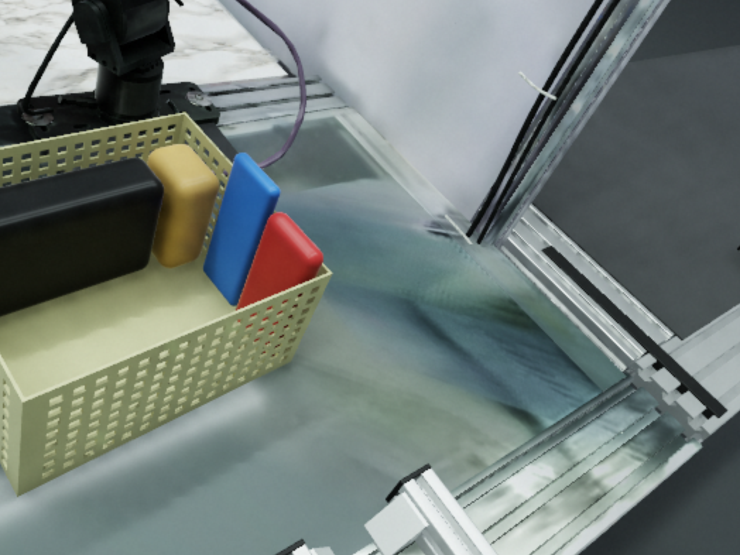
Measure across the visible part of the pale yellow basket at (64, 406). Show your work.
True span ≈ 22.8 cm
Edge pixels: (50, 138), (187, 412)
Span in pixels = √((187 − 50)² + (412 − 138)²) = 306 px
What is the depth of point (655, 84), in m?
1.254
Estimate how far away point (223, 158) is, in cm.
57.2
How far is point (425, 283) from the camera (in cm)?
69.7
